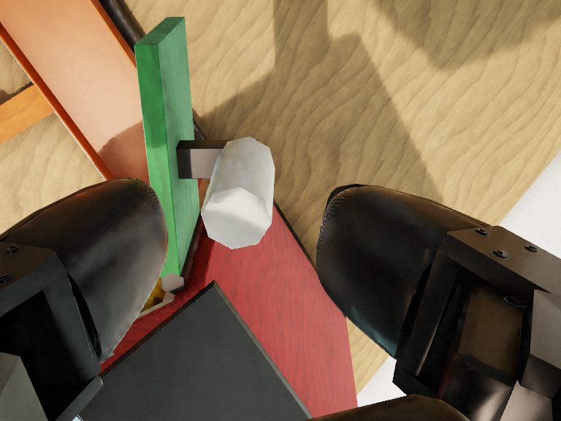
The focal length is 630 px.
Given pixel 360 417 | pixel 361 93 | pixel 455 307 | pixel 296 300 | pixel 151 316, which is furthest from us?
pixel 361 93

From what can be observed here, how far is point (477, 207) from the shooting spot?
0.260m

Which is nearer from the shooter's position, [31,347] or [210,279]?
[31,347]

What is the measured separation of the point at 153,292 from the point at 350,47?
120 mm

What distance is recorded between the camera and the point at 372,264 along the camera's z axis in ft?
0.319

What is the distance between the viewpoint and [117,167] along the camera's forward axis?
245 millimetres

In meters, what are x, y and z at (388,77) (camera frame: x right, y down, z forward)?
(0.041, -0.050, 0.238)

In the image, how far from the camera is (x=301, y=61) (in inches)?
9.27

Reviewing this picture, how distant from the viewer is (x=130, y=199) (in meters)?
0.106

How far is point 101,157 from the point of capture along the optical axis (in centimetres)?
24.4

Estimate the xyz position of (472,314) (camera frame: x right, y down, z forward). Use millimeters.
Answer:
(22, 12, 72)

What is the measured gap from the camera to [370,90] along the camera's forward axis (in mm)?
240

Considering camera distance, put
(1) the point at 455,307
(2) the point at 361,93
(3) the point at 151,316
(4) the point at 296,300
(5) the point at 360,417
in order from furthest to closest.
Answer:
(2) the point at 361,93
(4) the point at 296,300
(3) the point at 151,316
(1) the point at 455,307
(5) the point at 360,417

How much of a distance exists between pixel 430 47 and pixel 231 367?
0.467 feet

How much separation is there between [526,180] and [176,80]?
0.164m

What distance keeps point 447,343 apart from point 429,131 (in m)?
0.167

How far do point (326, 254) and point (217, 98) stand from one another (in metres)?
0.148

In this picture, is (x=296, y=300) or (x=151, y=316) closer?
(x=151, y=316)

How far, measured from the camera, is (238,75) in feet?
0.782

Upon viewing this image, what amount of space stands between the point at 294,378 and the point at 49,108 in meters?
0.137

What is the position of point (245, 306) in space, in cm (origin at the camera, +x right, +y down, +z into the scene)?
(-1.0, 2.6, 17.3)

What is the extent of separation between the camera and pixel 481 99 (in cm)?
24.1

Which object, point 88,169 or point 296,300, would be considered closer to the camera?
point 296,300
